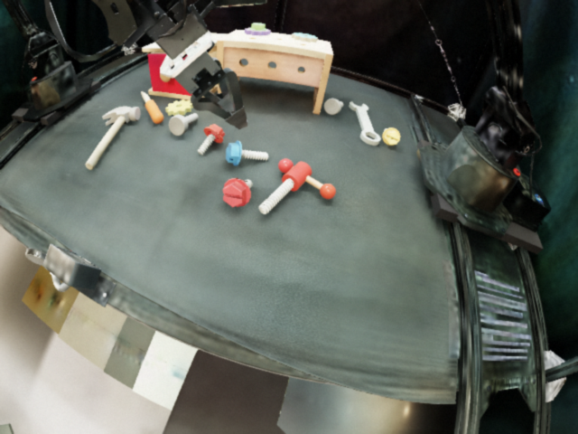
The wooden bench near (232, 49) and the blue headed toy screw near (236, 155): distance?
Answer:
About 23.0 centimeters
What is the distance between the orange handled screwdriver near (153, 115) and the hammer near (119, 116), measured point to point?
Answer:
About 7.3 centimeters
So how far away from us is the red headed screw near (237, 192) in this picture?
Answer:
About 27.2 centimeters
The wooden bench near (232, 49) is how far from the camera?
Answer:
About 37.6 centimeters
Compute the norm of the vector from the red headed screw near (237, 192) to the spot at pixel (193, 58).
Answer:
About 14.8 centimeters
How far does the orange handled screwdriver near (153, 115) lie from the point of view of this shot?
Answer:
About 37.1 centimeters
